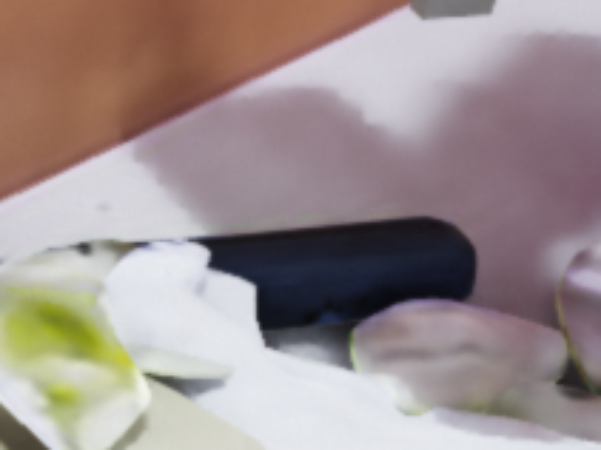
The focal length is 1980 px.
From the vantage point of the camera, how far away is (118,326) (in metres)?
0.345

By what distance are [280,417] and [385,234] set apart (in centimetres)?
8.0

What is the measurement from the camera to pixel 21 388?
0.298m

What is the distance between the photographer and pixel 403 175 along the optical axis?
0.476 meters

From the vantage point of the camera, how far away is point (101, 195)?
1.468 ft

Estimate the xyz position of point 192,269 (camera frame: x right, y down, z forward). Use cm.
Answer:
(-1.9, 0.8, 35.1)

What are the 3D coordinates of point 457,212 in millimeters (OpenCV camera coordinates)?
(36, -3, 461)

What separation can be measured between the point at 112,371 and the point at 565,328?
119mm

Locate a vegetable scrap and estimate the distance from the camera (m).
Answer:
[460,346], 0.381 m

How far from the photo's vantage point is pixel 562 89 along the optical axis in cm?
53.5

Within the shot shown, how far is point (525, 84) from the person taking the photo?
536mm

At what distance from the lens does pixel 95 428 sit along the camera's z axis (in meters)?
0.306

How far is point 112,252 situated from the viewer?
0.385 meters

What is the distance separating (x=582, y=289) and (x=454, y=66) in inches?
5.37
